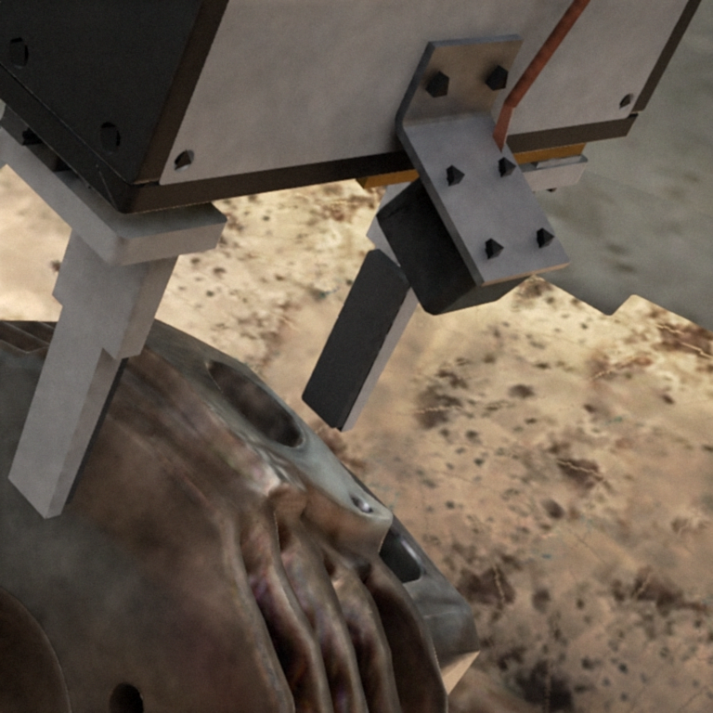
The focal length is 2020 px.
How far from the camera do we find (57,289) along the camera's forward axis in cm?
39.7

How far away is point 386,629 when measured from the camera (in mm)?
452

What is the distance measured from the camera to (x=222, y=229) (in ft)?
1.217

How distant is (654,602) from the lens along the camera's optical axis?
0.621m

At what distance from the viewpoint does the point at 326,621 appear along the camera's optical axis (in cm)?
43.2

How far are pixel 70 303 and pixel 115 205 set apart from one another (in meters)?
0.057

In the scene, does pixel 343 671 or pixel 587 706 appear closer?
pixel 343 671

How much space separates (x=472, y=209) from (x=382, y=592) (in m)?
0.111

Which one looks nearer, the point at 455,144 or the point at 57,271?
the point at 455,144

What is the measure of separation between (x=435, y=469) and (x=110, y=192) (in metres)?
0.315

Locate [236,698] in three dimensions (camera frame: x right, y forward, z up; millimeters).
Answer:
(-25, 413, -70)

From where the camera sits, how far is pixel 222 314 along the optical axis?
2.216 feet

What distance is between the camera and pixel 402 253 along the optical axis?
15.25 inches

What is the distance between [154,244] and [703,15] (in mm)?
509

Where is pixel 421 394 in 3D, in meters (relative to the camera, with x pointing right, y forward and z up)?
(0.021, 0.662, -0.012)

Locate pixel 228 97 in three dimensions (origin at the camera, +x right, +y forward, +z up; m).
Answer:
(-0.022, 0.341, 0.044)

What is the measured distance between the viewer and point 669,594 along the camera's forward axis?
0.623 metres

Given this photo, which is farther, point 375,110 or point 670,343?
point 670,343

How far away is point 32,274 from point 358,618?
0.902 feet

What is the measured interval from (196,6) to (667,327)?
0.393 meters

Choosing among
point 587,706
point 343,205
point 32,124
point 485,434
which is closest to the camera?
point 32,124

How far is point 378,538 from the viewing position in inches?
18.29

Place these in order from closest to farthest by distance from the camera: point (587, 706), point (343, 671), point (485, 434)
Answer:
point (343, 671)
point (587, 706)
point (485, 434)
